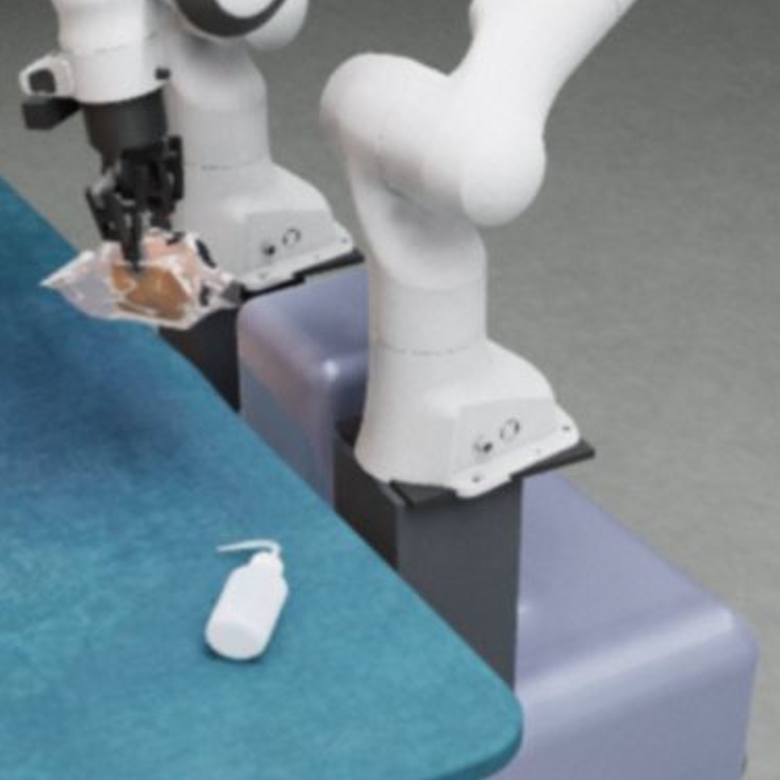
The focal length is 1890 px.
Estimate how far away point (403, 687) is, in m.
1.58
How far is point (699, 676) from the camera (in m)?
2.18
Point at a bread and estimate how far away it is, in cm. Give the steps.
Pixel: (188, 293)
Opposite edges: (137, 320), (150, 227)
Size in pixels = √((150 − 137)² + (320 − 227)²) = 94 px
Physical size ≈ 8.8 cm
Distance = focal length × physical size / size in pixels = 1890 × 8.8 / 94 = 176.9 cm
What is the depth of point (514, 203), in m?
1.62
